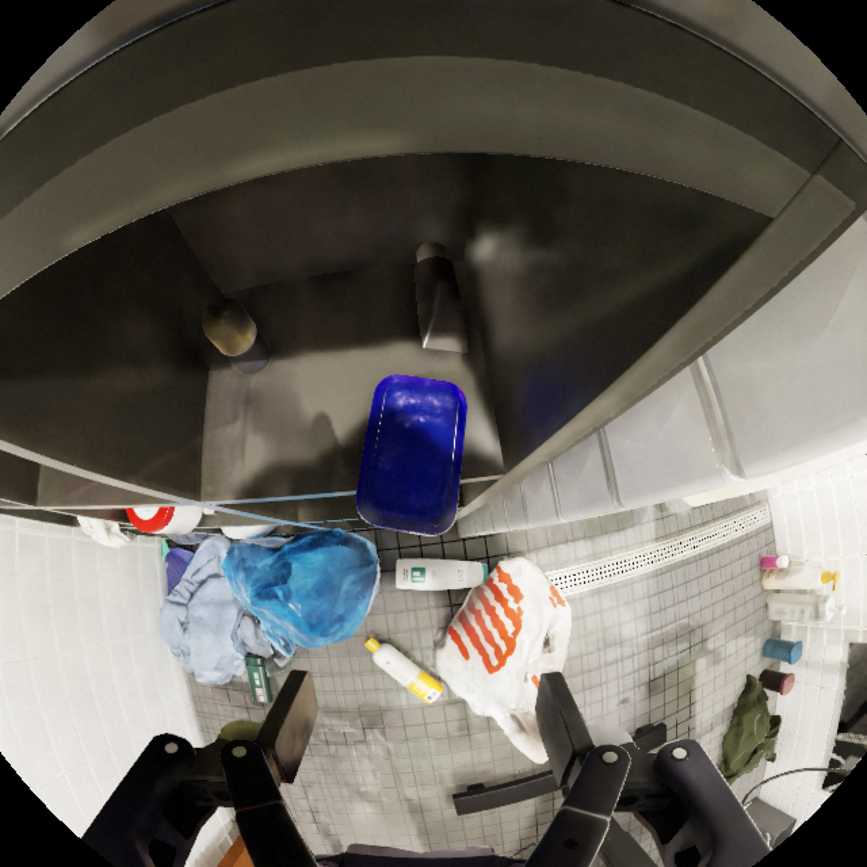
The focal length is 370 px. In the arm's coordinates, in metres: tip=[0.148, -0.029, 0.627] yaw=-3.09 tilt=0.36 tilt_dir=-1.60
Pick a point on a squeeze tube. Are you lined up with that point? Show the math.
Squeeze tube: at (435, 271)
Going straight down, the gripper lands at: (421, 566)
Gap right in the picture ≈ 0.006 m
Gap up in the picture ≈ 0.259 m
Picture right, in the arm's axes = (cos(yaw), sin(yaw)) = (cos(-3.09), sin(-3.09)) = (-0.999, -0.052)
Picture up, in the arm's axes = (-sin(yaw), cos(yaw)) = (0.052, -0.999)
Move = gap right × picture right + gap up × picture up = 0.006 × (-0.999, -0.052) + 0.259 × (0.052, -0.999) = (0.007, -0.259) m
Target = tip + move = (0.148, -0.029) + (0.007, -0.259) = (0.155, -0.288) m
Length of the move = √(0.007² + (-0.259)²) = 0.259 m
Lined up (within 0.02 m)? 0.259 ≥ 0.02, so no
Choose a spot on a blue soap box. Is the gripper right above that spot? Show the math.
Blue soap box: at (401, 430)
Going straight down, the gripper lands at: (421, 566)
Gap right in the picture ≈ -0.016 m
Gap up in the picture ≈ 0.124 m
Picture right, in the arm's axes = (cos(yaw), sin(yaw)) = (cos(-3.09), sin(-3.09)) = (-0.999, -0.052)
Picture up, in the arm's axes = (-sin(yaw), cos(yaw)) = (0.052, -0.999)
Move = gap right × picture right + gap up × picture up = -0.016 × (-0.999, -0.052) + 0.124 × (0.052, -0.999) = (0.022, -0.123) m
Target = tip + move = (0.148, -0.029) + (0.022, -0.123) = (0.170, -0.152) m
Length of the move = √(0.022² + (-0.123)²) = 0.125 m
Lined up (within 0.02 m)? 0.125 ≥ 0.02, so no
